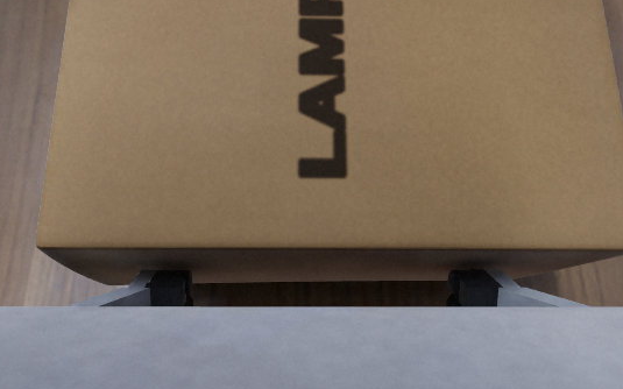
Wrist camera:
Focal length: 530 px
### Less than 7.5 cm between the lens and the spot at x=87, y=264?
no

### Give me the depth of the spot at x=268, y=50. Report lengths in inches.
5.6 in

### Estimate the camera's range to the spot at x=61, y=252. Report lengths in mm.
131 mm

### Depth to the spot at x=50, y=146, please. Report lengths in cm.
13.2 cm

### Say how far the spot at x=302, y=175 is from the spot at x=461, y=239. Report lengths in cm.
4.2 cm

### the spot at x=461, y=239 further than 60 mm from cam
yes

